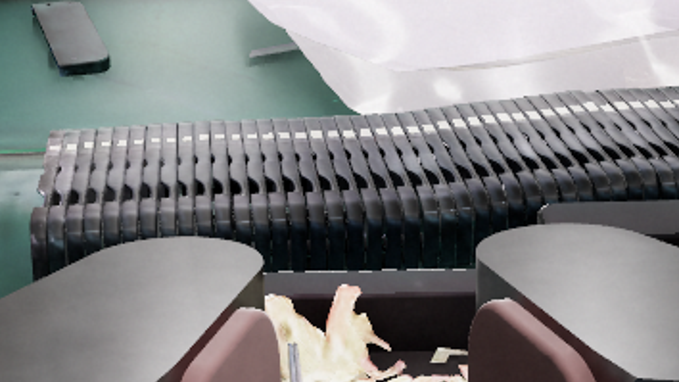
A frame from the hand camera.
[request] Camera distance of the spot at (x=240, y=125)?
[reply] 508 millimetres
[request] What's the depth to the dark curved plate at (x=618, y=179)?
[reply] 476 millimetres
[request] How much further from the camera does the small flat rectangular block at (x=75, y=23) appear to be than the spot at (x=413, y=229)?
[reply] 179 millimetres
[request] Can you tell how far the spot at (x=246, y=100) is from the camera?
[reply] 581 millimetres
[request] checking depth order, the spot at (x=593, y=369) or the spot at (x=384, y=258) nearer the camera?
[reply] The spot at (x=593, y=369)
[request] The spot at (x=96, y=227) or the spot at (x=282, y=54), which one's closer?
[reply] The spot at (x=96, y=227)
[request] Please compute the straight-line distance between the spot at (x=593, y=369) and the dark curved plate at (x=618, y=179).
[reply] 334 millimetres
